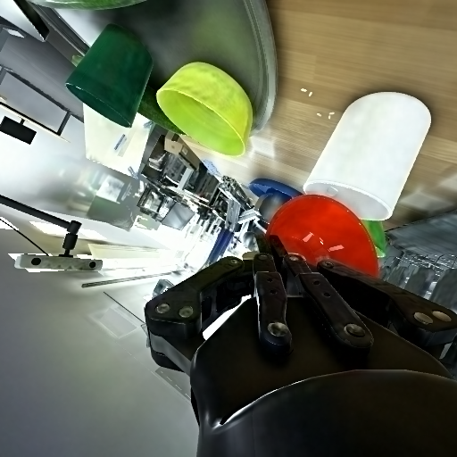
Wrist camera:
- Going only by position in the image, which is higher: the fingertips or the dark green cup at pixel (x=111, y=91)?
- In the image, the dark green cup at pixel (x=111, y=91) appears higher than the fingertips.
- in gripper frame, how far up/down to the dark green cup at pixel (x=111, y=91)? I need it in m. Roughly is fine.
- In the gripper's own frame, the vertical correction needed to align with the dark green cup at pixel (x=111, y=91) is 0.13 m up.
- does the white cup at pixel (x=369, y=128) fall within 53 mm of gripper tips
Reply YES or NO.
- NO
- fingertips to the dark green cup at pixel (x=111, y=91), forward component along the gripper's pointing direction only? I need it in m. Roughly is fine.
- Roughly 0.11 m ahead of the tips.
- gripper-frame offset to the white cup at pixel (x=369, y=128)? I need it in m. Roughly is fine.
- The fingertips will meet the white cup at pixel (x=369, y=128) after a gripper-frame move of 0.08 m to the right, 0.09 m up and 0.02 m forward.
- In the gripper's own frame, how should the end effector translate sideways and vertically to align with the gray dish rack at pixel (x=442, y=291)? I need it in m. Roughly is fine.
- The in-plane displacement from the gripper axis to the gray dish rack at pixel (x=442, y=291) amounts to 0.21 m to the right and 0.08 m down.
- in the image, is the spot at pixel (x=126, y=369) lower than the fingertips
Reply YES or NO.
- YES.
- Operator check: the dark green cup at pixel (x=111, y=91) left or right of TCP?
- It's left for the dark green cup at pixel (x=111, y=91).
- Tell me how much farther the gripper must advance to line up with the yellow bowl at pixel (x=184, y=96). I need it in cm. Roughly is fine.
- 17 cm more.
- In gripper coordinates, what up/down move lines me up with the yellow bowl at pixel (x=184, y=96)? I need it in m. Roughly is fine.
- The up/down move of the end effector in its own frame that lines it up with the yellow bowl at pixel (x=184, y=96) is 0.14 m up.
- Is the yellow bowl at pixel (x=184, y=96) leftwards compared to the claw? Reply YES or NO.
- YES
